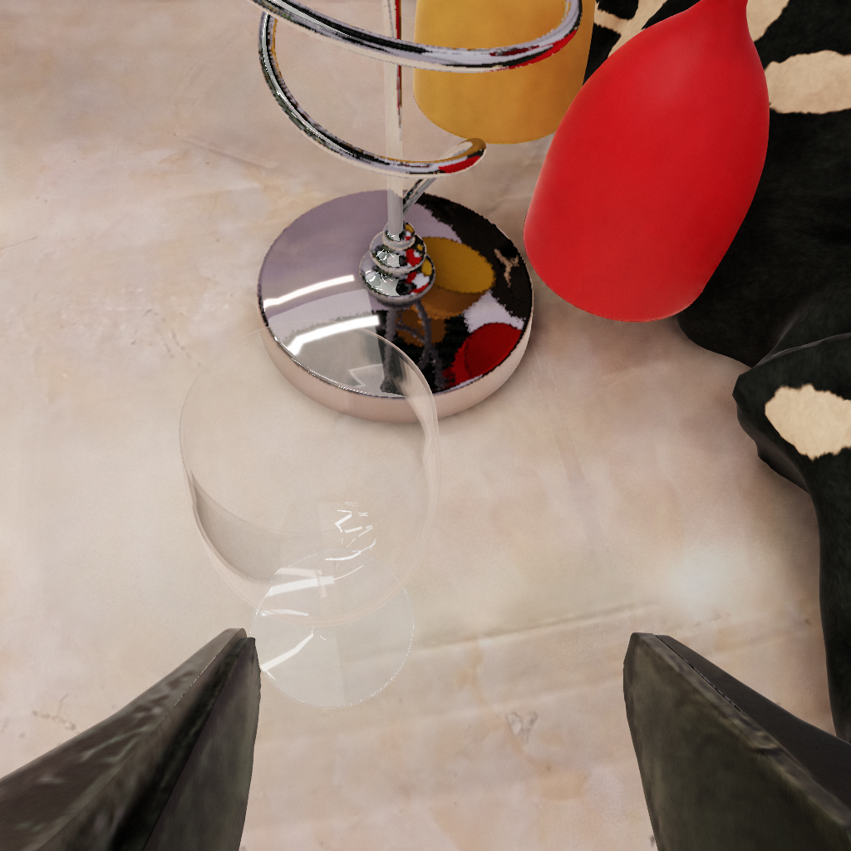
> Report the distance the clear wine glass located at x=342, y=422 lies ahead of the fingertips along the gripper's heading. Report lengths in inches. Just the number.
4.9
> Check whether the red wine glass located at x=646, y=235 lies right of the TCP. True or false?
true
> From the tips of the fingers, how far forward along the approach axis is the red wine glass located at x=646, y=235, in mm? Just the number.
190
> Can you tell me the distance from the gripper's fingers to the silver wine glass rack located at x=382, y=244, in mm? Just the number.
287
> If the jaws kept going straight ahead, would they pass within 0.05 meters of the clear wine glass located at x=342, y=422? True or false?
false
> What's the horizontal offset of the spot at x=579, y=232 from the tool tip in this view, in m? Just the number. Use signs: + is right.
+0.055
